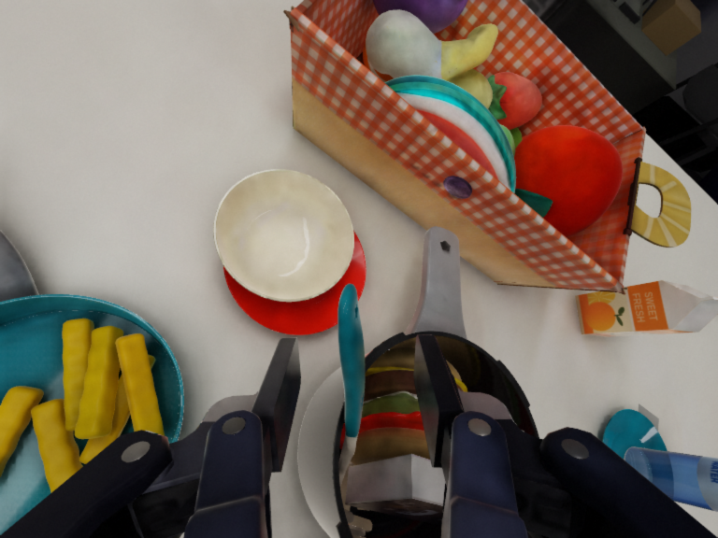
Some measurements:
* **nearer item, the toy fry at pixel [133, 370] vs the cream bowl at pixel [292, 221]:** The toy fry
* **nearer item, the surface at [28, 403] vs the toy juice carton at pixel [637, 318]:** The surface at [28, 403]
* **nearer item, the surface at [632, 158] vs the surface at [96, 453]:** The surface at [96, 453]
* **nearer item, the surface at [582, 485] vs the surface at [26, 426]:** The surface at [582, 485]
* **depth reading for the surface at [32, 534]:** 56 millimetres
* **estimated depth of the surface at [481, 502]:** 61 millimetres
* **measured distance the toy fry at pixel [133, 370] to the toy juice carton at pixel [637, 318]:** 373 millimetres
